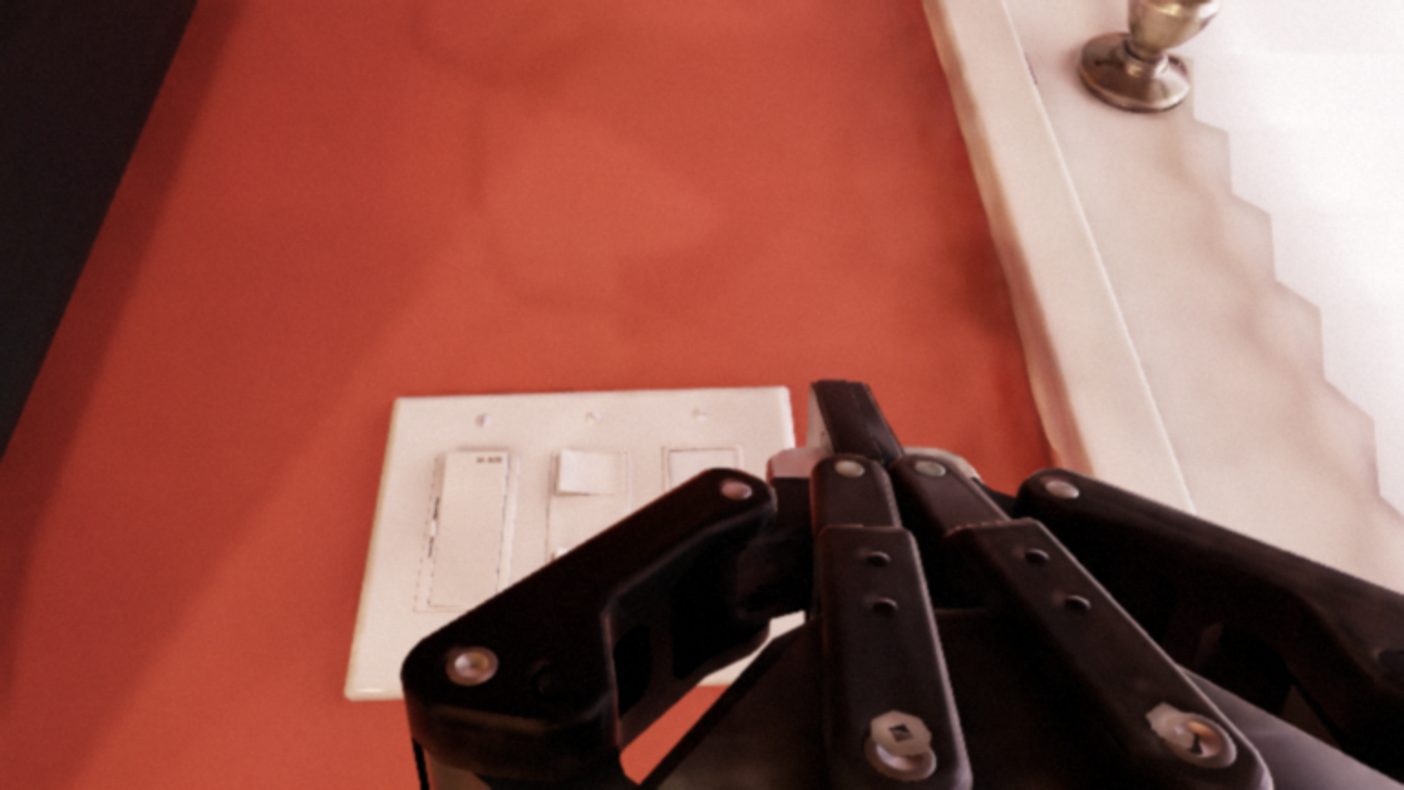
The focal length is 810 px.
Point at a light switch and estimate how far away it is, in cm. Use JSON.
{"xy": [472, 533], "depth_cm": 31.3}
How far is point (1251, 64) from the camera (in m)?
0.45
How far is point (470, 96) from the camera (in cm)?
45.4
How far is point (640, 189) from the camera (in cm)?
42.1
